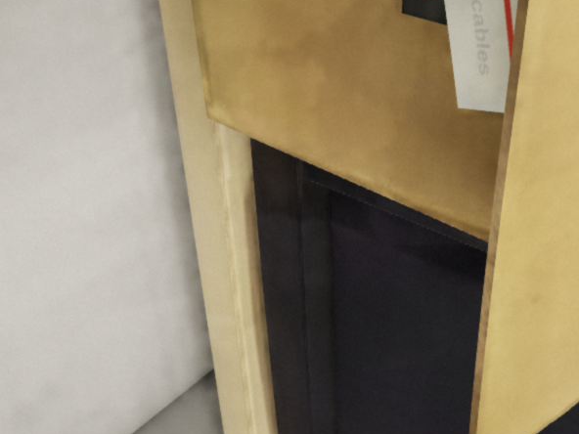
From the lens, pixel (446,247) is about 0.42 m away.
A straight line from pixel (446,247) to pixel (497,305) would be 0.27 m long.
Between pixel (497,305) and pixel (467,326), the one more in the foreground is pixel (497,305).
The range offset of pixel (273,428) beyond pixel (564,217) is 0.45 m.
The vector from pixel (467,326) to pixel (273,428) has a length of 0.23 m.
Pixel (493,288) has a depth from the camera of 0.16 m.
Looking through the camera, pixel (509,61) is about 0.25 m away.
